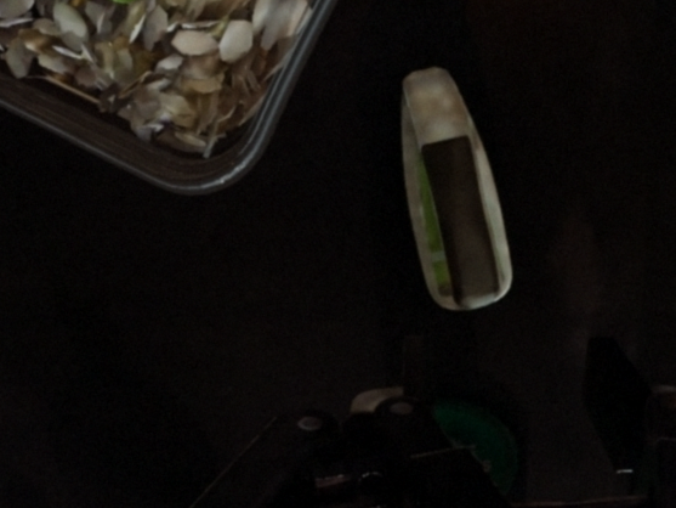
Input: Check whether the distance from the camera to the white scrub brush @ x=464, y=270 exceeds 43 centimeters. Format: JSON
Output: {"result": false}
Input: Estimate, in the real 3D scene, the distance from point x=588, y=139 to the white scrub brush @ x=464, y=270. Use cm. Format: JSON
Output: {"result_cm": 10}
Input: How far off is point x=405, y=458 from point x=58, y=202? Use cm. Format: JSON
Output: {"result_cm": 26}
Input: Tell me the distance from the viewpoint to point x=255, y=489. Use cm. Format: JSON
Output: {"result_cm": 9}
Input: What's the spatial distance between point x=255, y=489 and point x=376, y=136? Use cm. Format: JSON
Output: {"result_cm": 20}
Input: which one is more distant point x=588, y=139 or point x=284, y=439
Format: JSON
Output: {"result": "point x=588, y=139"}
